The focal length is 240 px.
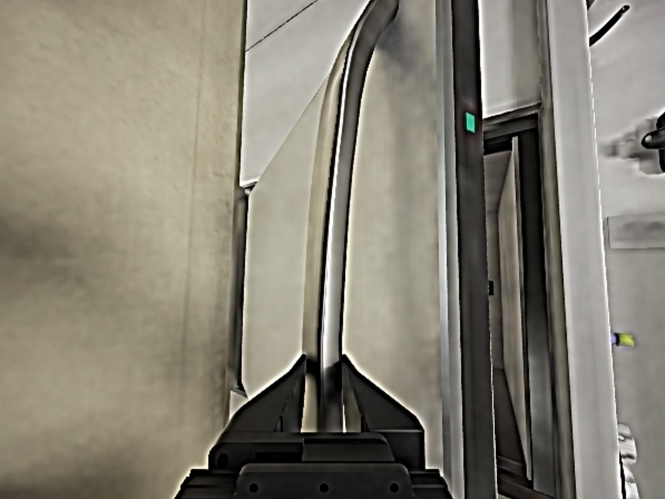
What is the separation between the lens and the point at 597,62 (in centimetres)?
82.6

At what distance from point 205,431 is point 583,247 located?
3.282 feet

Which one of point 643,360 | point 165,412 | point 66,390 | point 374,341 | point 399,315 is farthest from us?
point 643,360

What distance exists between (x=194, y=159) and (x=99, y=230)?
0.322 m

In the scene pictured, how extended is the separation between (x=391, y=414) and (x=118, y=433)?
2.593ft

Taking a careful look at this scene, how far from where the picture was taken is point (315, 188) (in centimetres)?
17.4

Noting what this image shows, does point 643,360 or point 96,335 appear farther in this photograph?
point 643,360

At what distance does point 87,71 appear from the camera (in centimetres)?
53.8

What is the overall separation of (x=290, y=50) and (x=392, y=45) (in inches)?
25.85

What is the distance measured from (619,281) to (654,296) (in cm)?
7.6

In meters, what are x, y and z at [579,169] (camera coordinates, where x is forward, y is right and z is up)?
(0.338, 0.332, 0.107)

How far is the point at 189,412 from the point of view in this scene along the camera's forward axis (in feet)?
2.270

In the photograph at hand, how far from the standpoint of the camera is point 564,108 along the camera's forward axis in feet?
1.158

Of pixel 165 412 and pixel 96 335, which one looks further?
pixel 165 412

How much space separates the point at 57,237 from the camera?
485 mm

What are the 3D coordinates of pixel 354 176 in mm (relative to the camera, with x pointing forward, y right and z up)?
(239, 21, 71)

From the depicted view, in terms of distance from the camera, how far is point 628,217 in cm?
75.2

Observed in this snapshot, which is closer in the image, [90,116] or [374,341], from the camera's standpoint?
[374,341]

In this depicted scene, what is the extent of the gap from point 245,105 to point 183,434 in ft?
3.321

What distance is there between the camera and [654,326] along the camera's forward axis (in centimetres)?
70.9

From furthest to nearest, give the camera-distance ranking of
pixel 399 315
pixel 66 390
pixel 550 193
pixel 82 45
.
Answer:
pixel 82 45 > pixel 66 390 > pixel 550 193 > pixel 399 315

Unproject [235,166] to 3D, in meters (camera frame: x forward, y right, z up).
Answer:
(0.864, -0.347, 0.295)

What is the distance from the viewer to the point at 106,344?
1.776 ft
